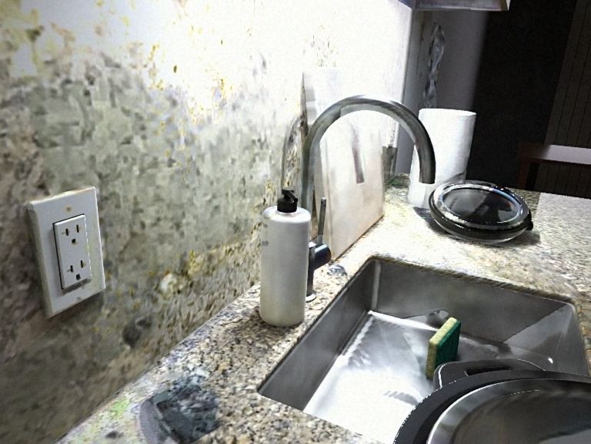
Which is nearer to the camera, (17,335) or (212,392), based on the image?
(17,335)

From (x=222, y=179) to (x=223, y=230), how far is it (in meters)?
0.082

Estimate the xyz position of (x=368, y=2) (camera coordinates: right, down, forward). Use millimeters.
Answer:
(178, -537, 1110)

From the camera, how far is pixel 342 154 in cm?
96.8

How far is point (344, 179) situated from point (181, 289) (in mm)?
476

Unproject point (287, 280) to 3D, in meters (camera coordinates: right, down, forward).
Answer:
(-0.012, 0.087, 0.673)

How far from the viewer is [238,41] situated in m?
0.647

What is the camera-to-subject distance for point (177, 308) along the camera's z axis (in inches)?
24.85

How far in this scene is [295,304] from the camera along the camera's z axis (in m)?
0.693

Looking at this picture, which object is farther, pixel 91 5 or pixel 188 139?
pixel 188 139

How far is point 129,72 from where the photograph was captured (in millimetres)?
478

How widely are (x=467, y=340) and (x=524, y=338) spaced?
0.106 m

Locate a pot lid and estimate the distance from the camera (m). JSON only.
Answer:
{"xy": [450, 206], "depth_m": 1.175}

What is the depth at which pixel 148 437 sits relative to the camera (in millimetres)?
486

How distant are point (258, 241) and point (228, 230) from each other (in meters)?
0.107

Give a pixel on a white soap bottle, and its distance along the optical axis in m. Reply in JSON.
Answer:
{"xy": [278, 284], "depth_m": 0.675}

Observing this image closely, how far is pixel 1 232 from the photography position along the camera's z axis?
0.385 metres

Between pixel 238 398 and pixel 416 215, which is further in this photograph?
pixel 416 215

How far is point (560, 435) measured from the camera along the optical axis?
281 millimetres
